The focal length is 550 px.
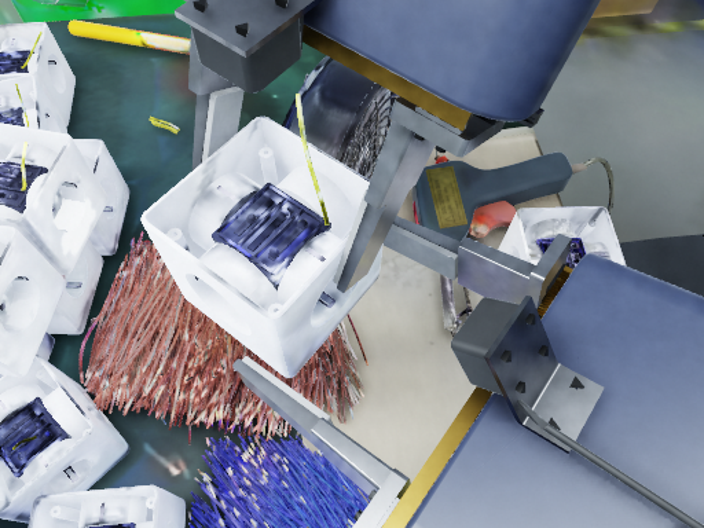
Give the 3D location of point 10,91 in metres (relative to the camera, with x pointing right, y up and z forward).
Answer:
(-0.327, 0.165, 0.523)

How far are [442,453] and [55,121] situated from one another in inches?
20.69

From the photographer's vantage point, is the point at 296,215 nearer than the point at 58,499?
Yes

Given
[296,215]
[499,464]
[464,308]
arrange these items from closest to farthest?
1. [499,464]
2. [296,215]
3. [464,308]

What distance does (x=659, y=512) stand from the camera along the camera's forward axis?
16.5 centimetres

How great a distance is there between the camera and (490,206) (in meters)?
0.519

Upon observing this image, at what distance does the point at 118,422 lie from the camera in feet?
1.427

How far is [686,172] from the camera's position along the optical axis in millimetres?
1514

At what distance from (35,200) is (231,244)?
0.197 m

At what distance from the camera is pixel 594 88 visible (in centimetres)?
166.8

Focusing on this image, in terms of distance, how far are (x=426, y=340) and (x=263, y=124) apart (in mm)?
274

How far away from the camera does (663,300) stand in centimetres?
20.8

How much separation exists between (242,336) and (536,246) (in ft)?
0.933

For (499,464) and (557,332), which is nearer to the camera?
(499,464)

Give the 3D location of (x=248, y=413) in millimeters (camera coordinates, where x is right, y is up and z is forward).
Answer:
(-80, -115, 422)

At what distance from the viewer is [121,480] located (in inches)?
16.30

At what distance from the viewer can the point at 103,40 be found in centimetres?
65.5
